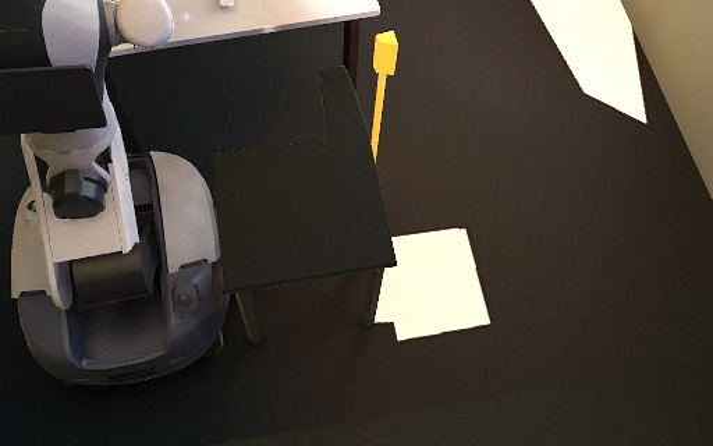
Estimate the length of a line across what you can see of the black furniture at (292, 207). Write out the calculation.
Real size ≈ 45.0 cm
Opposite edges: (218, 224), (381, 189)
Size in pixels = √((381 - 218)² + (224 - 189)²) = 167 px
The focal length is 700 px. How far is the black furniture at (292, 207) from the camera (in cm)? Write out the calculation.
Depth = focal length · real size / size in pixels = 700 · 45.0 / 167 = 188.6 cm
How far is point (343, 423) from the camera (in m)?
2.205
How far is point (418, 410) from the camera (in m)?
2.233
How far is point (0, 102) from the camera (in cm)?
143.2
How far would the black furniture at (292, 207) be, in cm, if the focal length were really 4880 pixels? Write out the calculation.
Depth = focal length · real size / size in pixels = 4880 · 45.0 / 167 = 1315.0 cm
